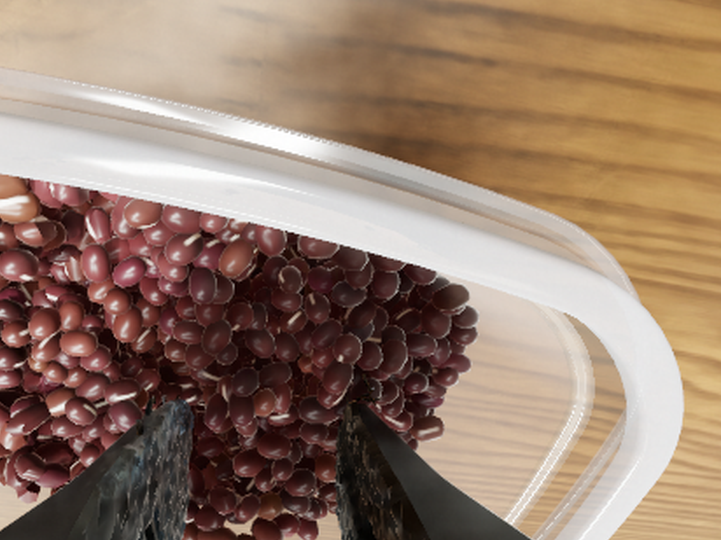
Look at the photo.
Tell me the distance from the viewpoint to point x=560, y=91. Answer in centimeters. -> 12.7 centimeters.
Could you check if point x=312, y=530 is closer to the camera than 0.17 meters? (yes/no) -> Yes.
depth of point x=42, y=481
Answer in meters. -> 0.089 meters.
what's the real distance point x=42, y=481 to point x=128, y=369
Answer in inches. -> 1.4 inches.
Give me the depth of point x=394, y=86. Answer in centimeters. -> 11.8 centimeters.
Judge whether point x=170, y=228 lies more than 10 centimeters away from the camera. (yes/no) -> No.
